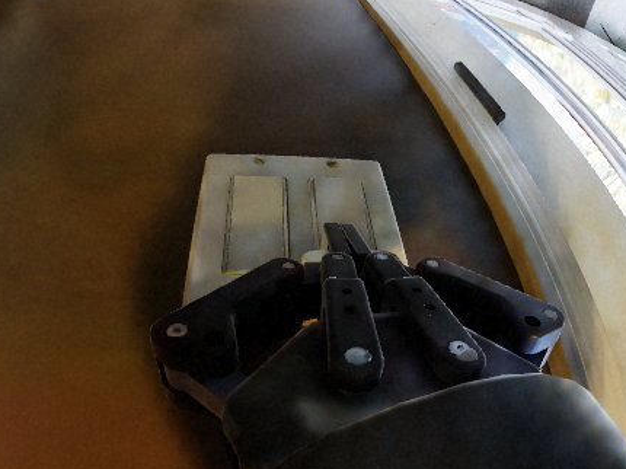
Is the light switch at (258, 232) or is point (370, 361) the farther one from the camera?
The light switch at (258, 232)
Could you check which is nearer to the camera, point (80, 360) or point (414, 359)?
Point (414, 359)
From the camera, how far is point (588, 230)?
23.8 cm
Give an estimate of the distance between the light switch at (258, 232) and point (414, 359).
11.7 cm
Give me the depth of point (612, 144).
37.3 cm
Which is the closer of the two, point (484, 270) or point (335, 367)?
Point (335, 367)
